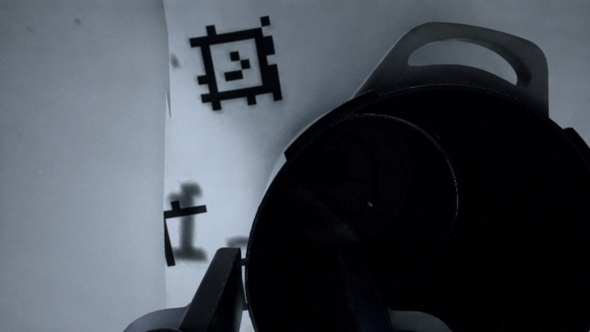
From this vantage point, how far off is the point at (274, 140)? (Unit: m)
roughly 0.170 metres
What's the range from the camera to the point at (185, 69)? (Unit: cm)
roughly 16.2 centimetres
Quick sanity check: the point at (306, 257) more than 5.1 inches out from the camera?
yes
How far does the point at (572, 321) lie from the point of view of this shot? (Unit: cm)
roughly 11.2 centimetres
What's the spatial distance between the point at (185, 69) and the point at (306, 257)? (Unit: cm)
roughly 11.4 centimetres
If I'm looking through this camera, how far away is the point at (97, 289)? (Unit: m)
roughly 0.182 metres
